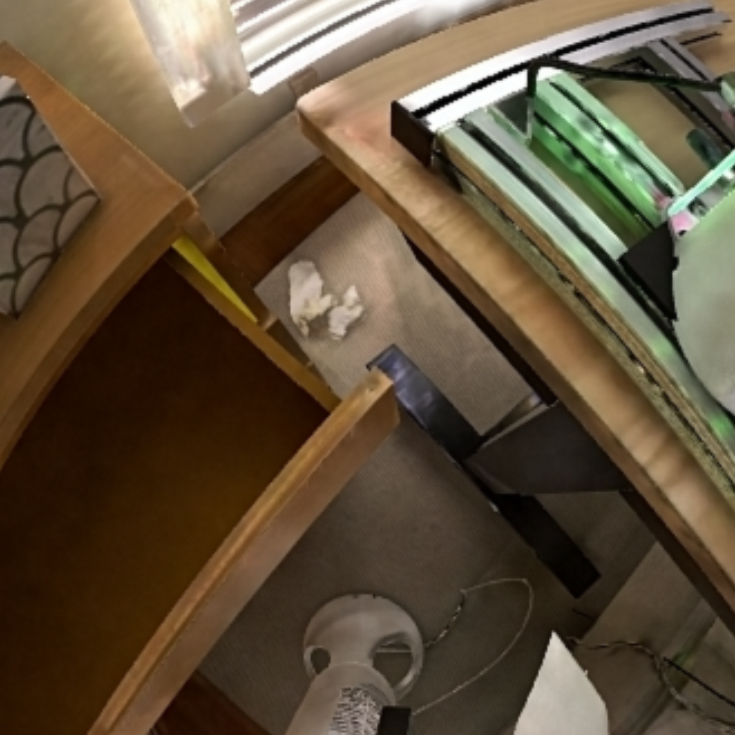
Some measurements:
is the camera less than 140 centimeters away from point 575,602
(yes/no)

yes

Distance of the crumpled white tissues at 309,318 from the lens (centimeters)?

109 centimeters

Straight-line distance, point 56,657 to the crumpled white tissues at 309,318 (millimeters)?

807 millimeters

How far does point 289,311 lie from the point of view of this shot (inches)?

44 inches

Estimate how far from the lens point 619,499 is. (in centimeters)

97 centimeters

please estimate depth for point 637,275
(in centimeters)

24 centimeters

